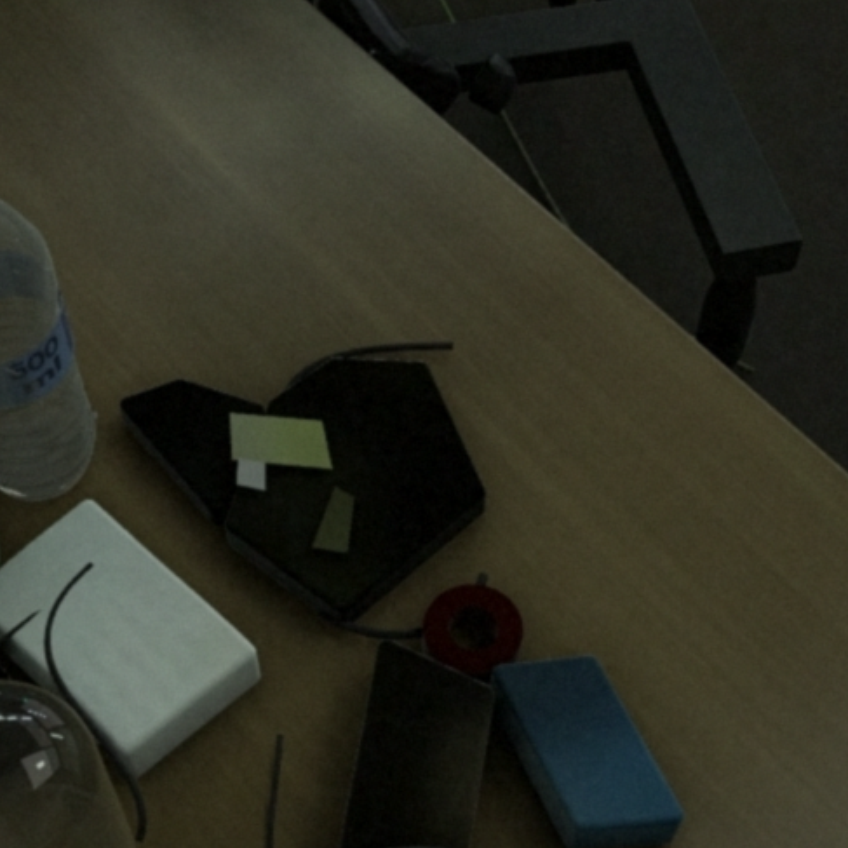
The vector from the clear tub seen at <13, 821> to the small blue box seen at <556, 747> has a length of 246 millimeters.
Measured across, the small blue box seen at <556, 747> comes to 54 millimeters.
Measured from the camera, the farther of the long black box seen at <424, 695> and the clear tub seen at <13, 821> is the long black box.
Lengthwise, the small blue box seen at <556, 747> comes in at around 94 millimeters.
